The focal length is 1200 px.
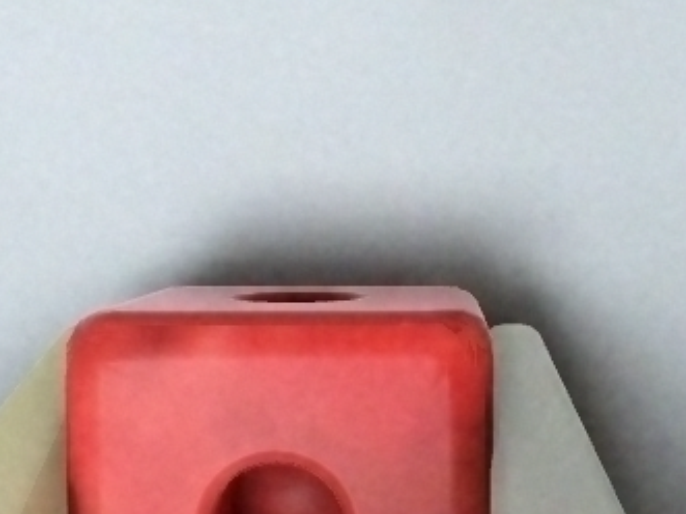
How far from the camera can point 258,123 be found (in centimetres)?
13.2

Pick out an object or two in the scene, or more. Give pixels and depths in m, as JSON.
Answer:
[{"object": "red cube", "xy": [218, 421], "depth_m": 0.095}]

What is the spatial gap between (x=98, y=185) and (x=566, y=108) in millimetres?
52

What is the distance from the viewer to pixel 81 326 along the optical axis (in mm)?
99

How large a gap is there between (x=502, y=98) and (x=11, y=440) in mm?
63

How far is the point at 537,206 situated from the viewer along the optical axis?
13.2 cm

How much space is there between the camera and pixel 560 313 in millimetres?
133

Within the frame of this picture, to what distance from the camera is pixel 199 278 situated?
135mm

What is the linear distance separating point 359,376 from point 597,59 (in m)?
0.054

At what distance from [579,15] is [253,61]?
0.036m

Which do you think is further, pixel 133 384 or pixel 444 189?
pixel 444 189

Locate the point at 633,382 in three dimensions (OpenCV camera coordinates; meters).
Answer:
(0.033, 0.014, 0.133)

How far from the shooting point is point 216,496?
0.316ft

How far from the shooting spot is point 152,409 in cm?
9.6

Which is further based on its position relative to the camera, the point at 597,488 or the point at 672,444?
the point at 672,444

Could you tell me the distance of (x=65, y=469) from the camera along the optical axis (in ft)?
0.323

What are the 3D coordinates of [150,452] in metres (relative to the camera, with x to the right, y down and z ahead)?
(-0.015, 0.015, 0.096)
